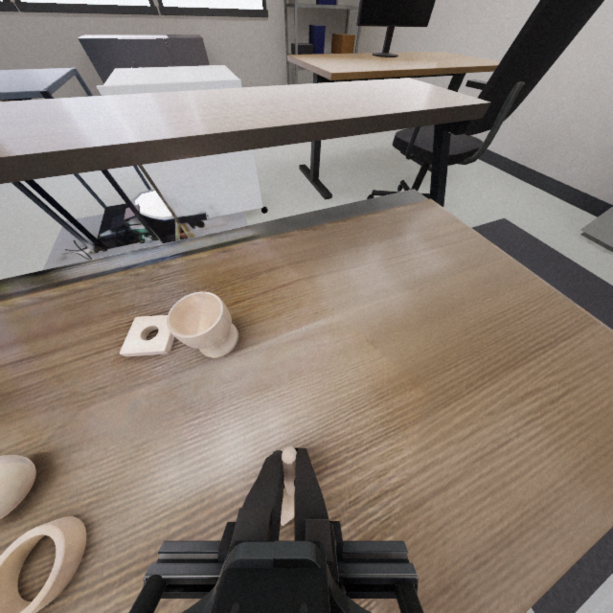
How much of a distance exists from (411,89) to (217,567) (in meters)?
0.524

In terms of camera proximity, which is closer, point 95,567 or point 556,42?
point 95,567

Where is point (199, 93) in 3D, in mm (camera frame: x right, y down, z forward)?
(-144, -287, 259)

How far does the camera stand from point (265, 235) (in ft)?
1.030

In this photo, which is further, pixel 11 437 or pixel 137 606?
pixel 11 437

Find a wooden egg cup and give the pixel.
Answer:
[195, 325]

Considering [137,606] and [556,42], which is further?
[556,42]

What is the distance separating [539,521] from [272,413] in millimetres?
212

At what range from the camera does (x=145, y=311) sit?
0.749ft

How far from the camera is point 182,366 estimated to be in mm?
195

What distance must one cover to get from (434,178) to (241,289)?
1.343 feet

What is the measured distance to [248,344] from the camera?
0.685ft

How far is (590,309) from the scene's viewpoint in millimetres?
1110

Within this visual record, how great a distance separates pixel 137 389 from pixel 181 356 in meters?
0.044

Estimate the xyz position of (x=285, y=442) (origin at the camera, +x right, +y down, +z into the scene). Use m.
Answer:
(-0.017, 0.115, 0.162)

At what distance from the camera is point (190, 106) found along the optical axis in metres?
0.224

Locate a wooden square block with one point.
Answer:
(134, 339)

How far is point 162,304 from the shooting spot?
23.5 cm

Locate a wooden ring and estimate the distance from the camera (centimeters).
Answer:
(70, 541), 12.3 centimeters

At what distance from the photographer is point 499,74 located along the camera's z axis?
803mm
